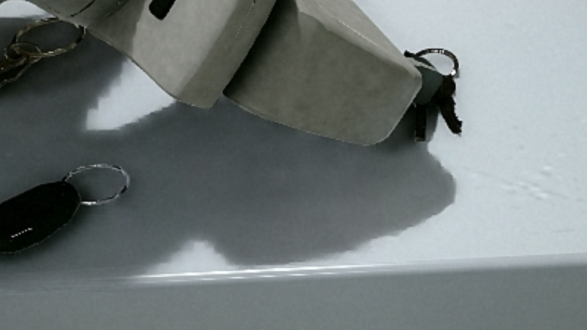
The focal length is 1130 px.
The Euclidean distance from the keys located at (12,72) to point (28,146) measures 6.5cm.
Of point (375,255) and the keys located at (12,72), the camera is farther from the keys located at (12,72).
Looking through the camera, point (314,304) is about 46.9cm away.
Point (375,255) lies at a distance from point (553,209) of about 7.8cm.
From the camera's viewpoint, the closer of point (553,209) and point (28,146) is point (553,209).
